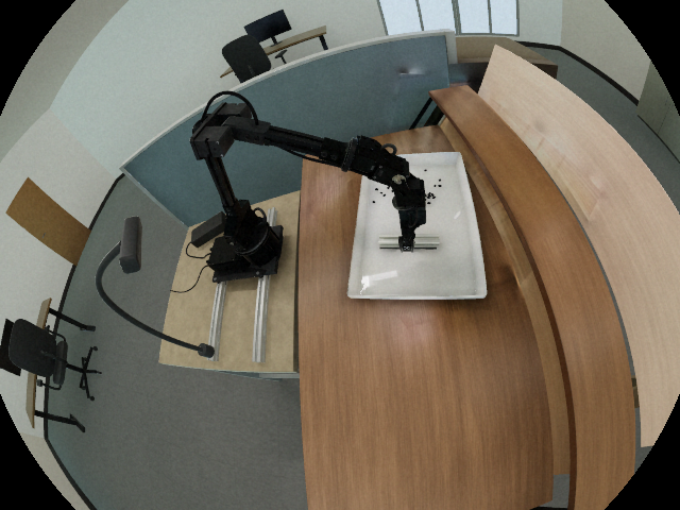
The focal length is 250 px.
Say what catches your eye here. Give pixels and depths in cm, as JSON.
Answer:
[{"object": "silver aluminium profile bar", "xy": [432, 238], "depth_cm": 48.0}]

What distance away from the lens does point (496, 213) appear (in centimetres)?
47.0

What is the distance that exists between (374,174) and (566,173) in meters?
0.40

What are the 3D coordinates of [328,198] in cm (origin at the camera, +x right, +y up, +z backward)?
(-2.9, 14.8, -64.8)

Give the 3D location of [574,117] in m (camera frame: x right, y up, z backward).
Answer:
(0.449, 0.263, -0.282)

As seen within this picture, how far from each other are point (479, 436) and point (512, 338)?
18.0cm

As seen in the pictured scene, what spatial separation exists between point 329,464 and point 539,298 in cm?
47.7

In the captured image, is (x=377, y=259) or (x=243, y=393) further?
(x=243, y=393)

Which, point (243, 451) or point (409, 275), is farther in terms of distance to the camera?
point (243, 451)

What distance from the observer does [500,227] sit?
1.501 feet

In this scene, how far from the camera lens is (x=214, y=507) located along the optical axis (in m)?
0.83

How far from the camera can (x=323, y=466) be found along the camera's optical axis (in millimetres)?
340

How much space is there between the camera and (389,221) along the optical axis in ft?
1.81

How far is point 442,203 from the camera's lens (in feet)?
1.76

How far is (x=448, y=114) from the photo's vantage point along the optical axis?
1.726 ft

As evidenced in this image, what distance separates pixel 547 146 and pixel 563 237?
0.23 metres

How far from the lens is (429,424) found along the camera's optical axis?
33.6cm
